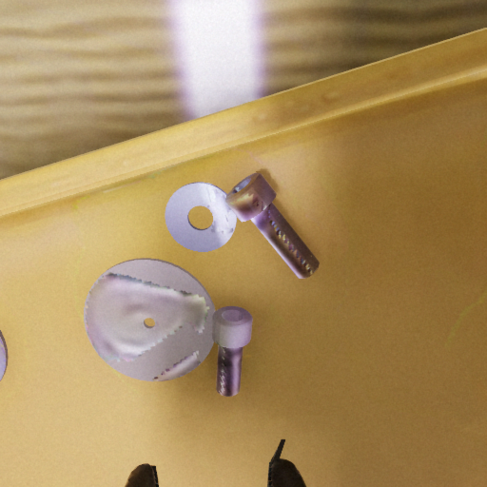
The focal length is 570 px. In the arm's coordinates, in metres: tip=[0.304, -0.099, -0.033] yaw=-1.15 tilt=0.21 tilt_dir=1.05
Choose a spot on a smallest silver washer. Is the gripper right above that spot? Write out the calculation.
Smallest silver washer: at (203, 242)
Where the gripper would land: (239, 358)
Offset right in the image ≈ -0.011 m
Offset up in the image ≈ 0.028 m
Image right, in the arm's axes = (cos(yaw), sin(yaw)) = (cos(-1.15), sin(-1.15)) = (0.408, -0.913)
Image up, in the arm's axes = (-sin(yaw), cos(yaw)) = (0.913, 0.408)
Move = offset right × image right + offset up × image up = -0.011 × (0.408, -0.913) + 0.028 × (0.913, 0.408) = (0.021, 0.021) m
Goal = tip + move = (0.304, -0.099) + (0.021, 0.021) = (0.325, -0.078) m
Distance to move = √(0.021² + 0.021²) = 0.030 m
Lined up (within 0.02 m)? 0.030 ≥ 0.02, so no
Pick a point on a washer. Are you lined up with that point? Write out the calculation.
Washer: at (128, 299)
Where the gripper would land: (239, 358)
Offset right in the image ≈ -0.029 m
Offset up in the image ≈ 0.011 m
Image right, in the arm's axes = (cos(yaw), sin(yaw)) = (cos(-1.15), sin(-1.15)) = (0.408, -0.913)
Image up, in the arm's axes = (-sin(yaw), cos(yaw)) = (0.913, 0.408)
Move = offset right × image right + offset up × image up = -0.029 × (0.408, -0.913) + 0.011 × (0.913, 0.408) = (-0.002, 0.031) m
Goal = tip + move = (0.304, -0.099) + (-0.002, 0.031) = (0.302, -0.068) m
Distance to move = √((-0.002)² + 0.031²) = 0.031 m
Lined up (within 0.02 m)? 0.031 ≥ 0.02, so no
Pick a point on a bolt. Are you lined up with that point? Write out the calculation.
Bolt: at (237, 335)
Where the gripper would land: (239, 358)
Offset right in the image ≈ -0.001 m
Offset up in the image ≈ 0.008 m
Image right, in the arm's axes = (cos(yaw), sin(yaw)) = (cos(-1.15), sin(-1.15)) = (0.408, -0.913)
Image up, in the arm's axes = (-sin(yaw), cos(yaw)) = (0.913, 0.408)
Move = offset right × image right + offset up × image up = -0.001 × (0.408, -0.913) + 0.008 × (0.913, 0.408) = (0.007, 0.004) m
Goal = tip + move = (0.304, -0.099) + (0.007, 0.004) = (0.311, -0.095) m
Distance to move = √(0.007² + 0.004²) = 0.008 m
Lined up (within 0.02 m)? 0.008 < 0.02, so yes
